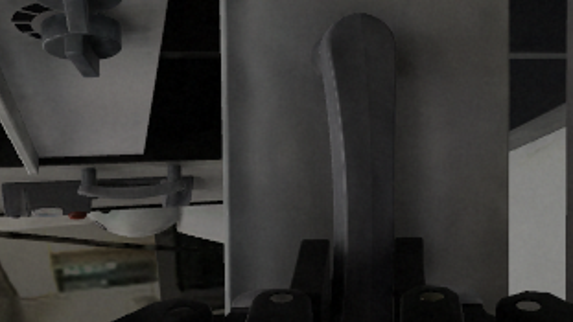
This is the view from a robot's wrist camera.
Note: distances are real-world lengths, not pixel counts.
[request] Say how far the spot at 129,227 is from the spot at 115,149. Use a full sentence.
[reply] distance from the spot at 129,227 to the spot at 115,149 is roughly 17.5 inches
[request] Say how far the spot at 430,28 is from the spot at 380,124. Use a full sentence.
[reply] distance from the spot at 430,28 to the spot at 380,124 is roughly 1.8 inches
[request] Say how far the spot at 271,52 is from the spot at 317,92. Use a full sentence.
[reply] distance from the spot at 271,52 to the spot at 317,92 is roughly 0.7 inches
[request] Check if the spot at 572,286 is closer to camera than the spot at 271,52.
[reply] No.
[request] Which of these two is further from the camera: the spot at 129,227, the spot at 317,92? Use a full sentence.
[reply] Between the spot at 317,92 and the spot at 129,227, the one that lies farther from the camera is the spot at 129,227.
[request] For this image, determine the depth of the spot at 380,124. Use a full sentence.
[reply] Looking through the camera, the spot at 380,124 is about 7.3 inches away.
[request] what depth is the spot at 115,149 at
Use a full sentence.
[reply] The spot at 115,149 lies at roughly 28.7 inches from the camera.
